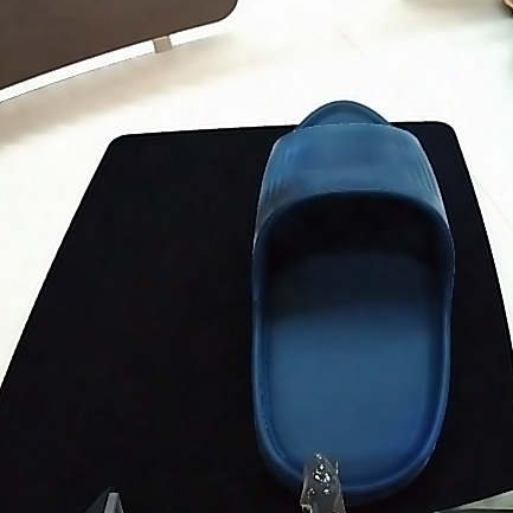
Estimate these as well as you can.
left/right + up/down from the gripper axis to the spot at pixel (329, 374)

54mm right / 27mm down.

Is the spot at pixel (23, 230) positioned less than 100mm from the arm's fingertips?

no

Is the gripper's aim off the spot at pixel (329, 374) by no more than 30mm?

no

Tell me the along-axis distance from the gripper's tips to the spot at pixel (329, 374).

95mm.

